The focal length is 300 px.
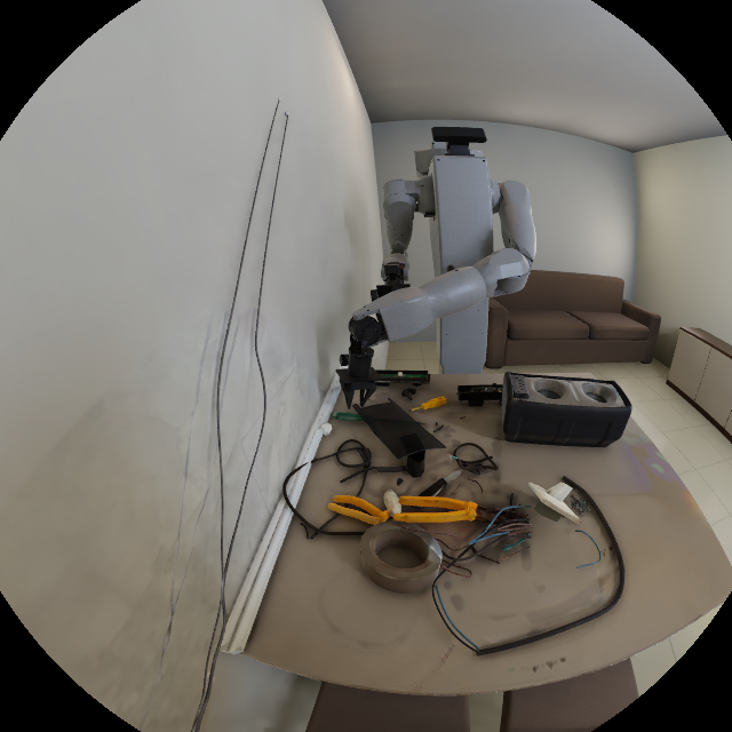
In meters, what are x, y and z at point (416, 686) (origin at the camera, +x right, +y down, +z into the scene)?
(0.062, 0.388, 0.201)

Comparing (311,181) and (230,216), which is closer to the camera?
(230,216)

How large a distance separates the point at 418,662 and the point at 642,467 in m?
0.613

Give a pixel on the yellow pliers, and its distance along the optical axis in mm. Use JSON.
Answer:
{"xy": [378, 514], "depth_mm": 464}

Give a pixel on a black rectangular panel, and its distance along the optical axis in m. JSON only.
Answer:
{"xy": [418, 438], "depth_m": 0.616}

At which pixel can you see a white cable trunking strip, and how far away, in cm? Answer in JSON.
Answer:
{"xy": [239, 645], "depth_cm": 24.4}

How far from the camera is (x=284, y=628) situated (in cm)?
28.7

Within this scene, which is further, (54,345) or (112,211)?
(112,211)

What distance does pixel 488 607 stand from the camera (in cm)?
29.0

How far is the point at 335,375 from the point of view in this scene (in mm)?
1001

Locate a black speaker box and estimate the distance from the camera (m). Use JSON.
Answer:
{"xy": [605, 424], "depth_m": 0.486}

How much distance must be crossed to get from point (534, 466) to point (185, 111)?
850 mm

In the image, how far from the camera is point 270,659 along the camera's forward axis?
0.784 ft

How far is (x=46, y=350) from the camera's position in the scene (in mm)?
125

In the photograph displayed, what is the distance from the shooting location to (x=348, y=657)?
249mm

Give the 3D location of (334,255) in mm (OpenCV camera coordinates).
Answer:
(-116, -406, 1033)

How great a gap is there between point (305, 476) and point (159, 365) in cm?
40.5

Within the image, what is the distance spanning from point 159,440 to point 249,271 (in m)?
0.308

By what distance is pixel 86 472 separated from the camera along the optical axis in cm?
15.2

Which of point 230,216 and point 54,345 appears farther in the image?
point 230,216

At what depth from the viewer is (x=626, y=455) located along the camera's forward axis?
0.481m
